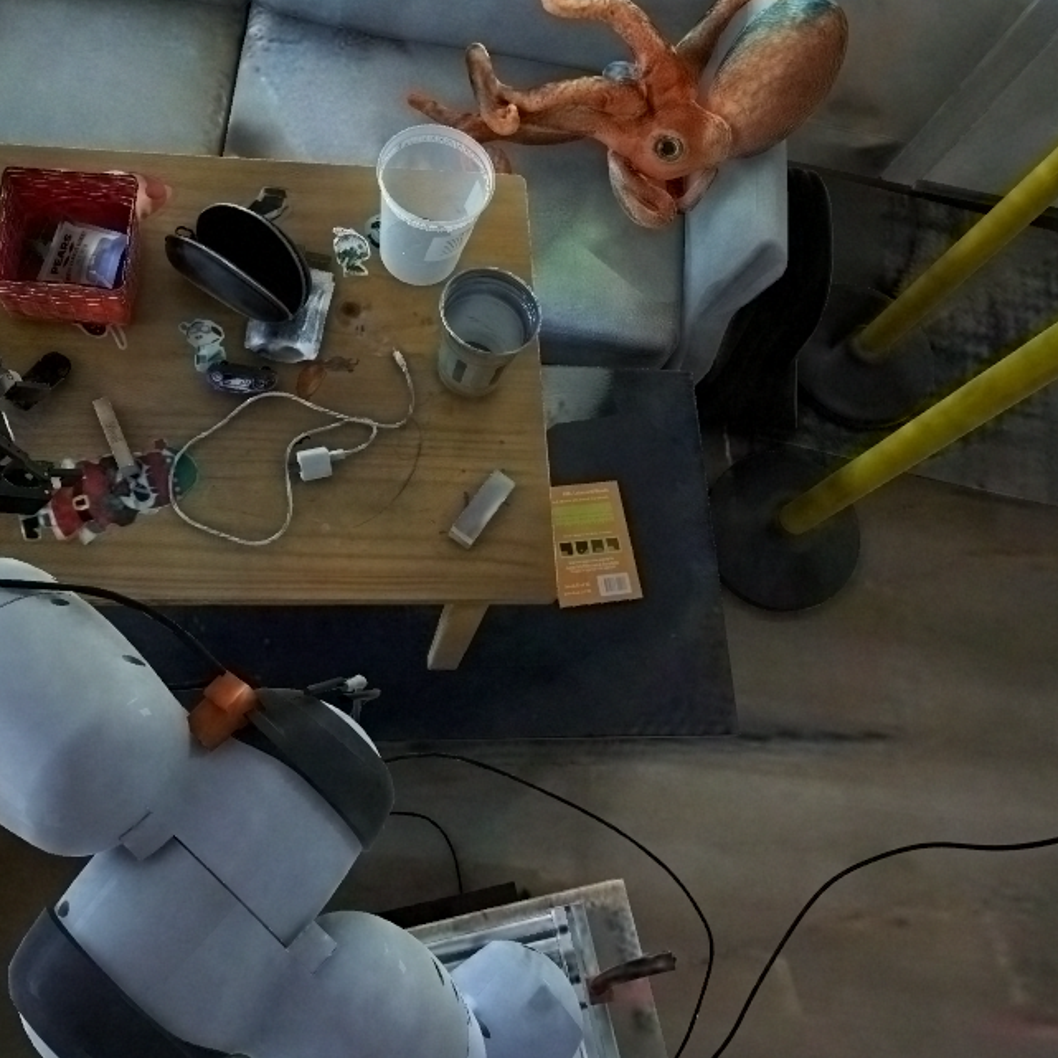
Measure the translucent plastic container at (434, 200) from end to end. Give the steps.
Actual size ~ 16.2 cm
Endpoints: (433, 125), (440, 281)
Size in pixels = sqrt((440 - 433)**2 + (281 - 125)**2) = 156 px
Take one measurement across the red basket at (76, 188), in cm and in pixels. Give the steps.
Actual size ~ 14.7 cm
Endpoints: (57, 321), (67, 171)
Size in pixels = sqrt((67 - 57)**2 + (321 - 171)**2) = 150 px
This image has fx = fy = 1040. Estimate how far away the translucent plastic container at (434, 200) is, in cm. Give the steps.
Depth = focal length * actual size / size in pixels = 1040 * 16.2 / 156 = 108.0 cm
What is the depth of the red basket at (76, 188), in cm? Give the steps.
Depth = focal length * actual size / size in pixels = 1040 * 14.7 / 150 = 101.9 cm
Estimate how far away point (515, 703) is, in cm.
151.7
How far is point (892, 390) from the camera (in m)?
2.237
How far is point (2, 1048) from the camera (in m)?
1.608
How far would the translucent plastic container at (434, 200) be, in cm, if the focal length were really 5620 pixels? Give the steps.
Depth = focal length * actual size / size in pixels = 5620 * 16.2 / 156 = 583.6 cm
